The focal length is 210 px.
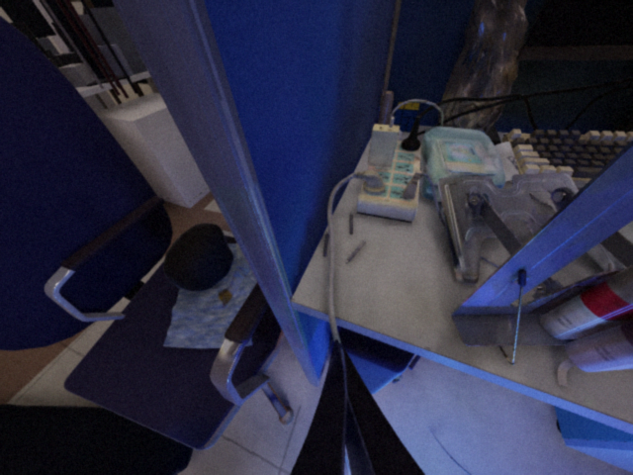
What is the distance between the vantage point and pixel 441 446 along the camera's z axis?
0.68m

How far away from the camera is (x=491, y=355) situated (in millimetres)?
219

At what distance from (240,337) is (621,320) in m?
0.41

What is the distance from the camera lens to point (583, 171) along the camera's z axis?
0.35 m

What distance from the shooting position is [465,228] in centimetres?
29.7

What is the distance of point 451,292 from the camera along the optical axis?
0.27 meters

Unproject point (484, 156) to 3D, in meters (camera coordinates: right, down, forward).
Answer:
(0.295, -0.142, 0.374)

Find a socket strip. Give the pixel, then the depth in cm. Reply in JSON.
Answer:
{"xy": [398, 166], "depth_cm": 40.2}

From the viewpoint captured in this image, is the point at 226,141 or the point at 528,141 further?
the point at 528,141

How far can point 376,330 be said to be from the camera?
242mm

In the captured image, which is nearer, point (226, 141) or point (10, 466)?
point (226, 141)

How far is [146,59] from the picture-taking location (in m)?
0.10

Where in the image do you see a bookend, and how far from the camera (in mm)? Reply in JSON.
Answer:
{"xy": [600, 214], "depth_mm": 116}

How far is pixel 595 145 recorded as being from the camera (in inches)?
15.15

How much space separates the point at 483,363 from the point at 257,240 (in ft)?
0.83

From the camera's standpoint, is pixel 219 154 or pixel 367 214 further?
pixel 367 214

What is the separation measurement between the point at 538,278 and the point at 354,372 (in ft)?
0.59

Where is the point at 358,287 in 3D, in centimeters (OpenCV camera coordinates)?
(5.5, 6.5, 27.8)

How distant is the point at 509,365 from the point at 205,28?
34.4 centimetres
